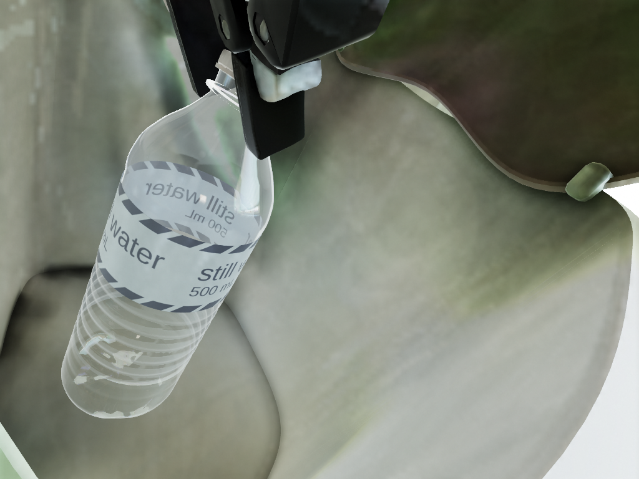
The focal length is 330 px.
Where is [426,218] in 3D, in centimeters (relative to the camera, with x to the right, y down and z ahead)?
(5.9, -1.2, 18.2)

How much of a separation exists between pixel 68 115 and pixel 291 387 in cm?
22.5

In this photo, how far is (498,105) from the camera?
16.2cm

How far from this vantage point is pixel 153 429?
0.633 ft

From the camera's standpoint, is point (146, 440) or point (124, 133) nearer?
point (146, 440)

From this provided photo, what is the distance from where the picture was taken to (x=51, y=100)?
0.606 ft

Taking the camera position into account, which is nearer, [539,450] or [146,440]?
[539,450]

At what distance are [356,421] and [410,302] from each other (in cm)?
6.6

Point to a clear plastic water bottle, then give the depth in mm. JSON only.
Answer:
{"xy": [191, 231], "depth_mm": 123}

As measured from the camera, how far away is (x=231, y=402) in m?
0.231

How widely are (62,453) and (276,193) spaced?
19.9 cm

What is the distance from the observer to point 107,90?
199mm

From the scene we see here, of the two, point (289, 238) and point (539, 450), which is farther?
point (289, 238)

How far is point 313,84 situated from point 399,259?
0.122m

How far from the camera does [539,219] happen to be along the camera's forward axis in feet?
0.464

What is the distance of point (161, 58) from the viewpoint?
8.10 inches

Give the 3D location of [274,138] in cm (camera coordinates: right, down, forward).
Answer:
(-1.6, -3.5, 11.5)

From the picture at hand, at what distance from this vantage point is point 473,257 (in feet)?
0.525
